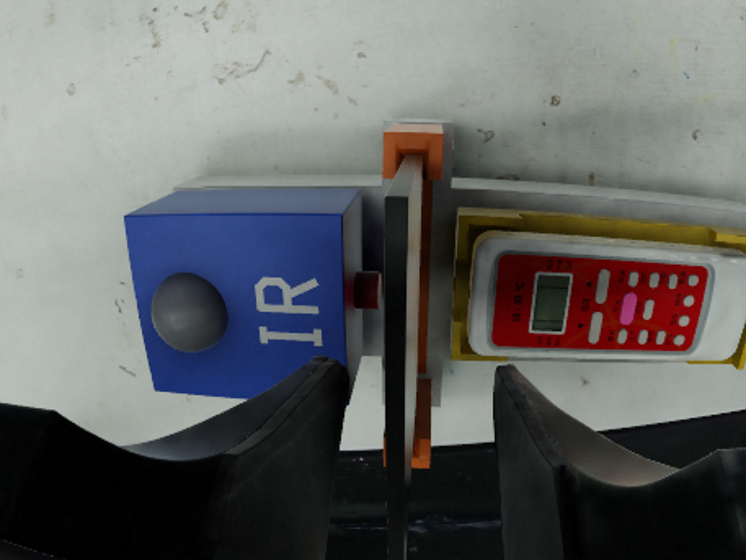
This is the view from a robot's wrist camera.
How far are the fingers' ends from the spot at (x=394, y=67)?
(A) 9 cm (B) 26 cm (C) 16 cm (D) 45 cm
(C) 16 cm
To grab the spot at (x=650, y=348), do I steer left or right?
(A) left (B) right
(B) right
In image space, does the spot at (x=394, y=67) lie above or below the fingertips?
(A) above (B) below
(A) above
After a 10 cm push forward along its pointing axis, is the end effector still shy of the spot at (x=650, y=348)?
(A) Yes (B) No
(B) No
